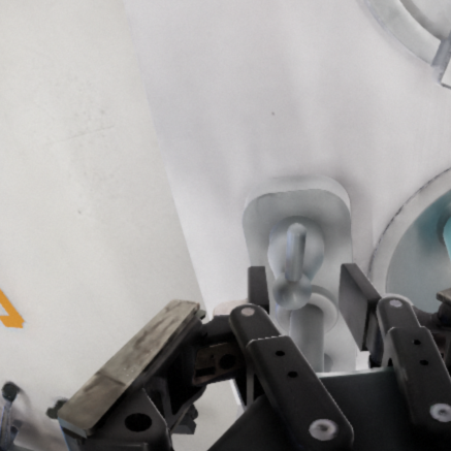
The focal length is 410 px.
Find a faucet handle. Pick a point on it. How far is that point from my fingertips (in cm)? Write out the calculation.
Where the fingertips would meet: at (301, 285), depth ≈ 17.1 cm
Faucet handle: at (287, 261), depth ≈ 16.5 cm
Ahead = object depth − fingertip depth = 16.5 − 17.1 = -0.6 cm
Right of the fingertips ≈ -0.7 cm
Down from the fingertips ≈ -1.1 cm
Total distance = √(ahead² + right² + down²) = √((-0.6)² + (-0.7)² + (-1.1)²) = 1.4 cm
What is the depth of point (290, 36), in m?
0.178
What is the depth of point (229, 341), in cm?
11.9
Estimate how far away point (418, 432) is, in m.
0.068
